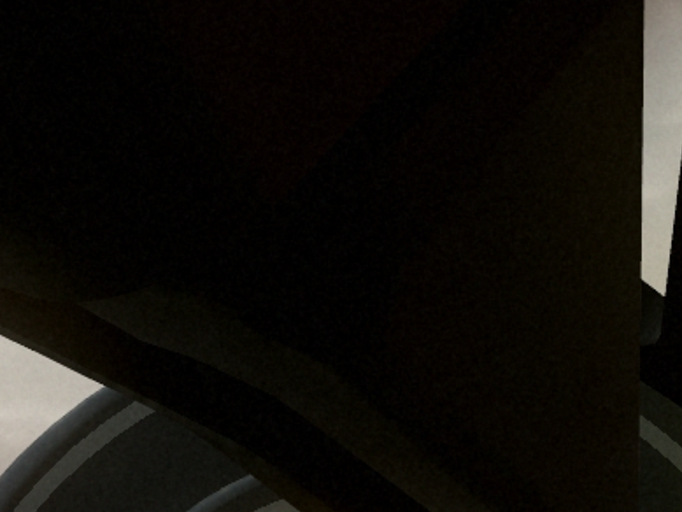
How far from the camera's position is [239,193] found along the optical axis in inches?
1.71

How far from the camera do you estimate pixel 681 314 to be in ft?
0.37

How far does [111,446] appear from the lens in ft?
0.41

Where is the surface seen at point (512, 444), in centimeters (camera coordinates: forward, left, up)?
(6.7, -0.8, -0.9)

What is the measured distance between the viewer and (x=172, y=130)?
0.137 feet

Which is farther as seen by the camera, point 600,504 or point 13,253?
point 600,504

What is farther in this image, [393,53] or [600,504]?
[600,504]

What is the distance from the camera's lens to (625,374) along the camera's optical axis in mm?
77

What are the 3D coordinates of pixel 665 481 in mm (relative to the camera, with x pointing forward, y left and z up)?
(124, -27, -19)

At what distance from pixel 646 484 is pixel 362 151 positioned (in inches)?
3.30

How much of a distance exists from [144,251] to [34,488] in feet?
0.27

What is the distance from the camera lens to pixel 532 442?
0.226ft

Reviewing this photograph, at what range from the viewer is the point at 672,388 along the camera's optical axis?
0.12m

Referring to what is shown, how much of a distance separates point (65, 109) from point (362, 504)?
72mm

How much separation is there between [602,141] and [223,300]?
0.061 ft

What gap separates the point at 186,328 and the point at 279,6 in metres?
0.02

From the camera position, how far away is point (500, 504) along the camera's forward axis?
0.234ft

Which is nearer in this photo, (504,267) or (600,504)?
(504,267)

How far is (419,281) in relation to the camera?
5.1 centimetres

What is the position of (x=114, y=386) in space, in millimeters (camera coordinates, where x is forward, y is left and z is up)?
(104, 16, -9)

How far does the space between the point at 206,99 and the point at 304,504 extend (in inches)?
2.88
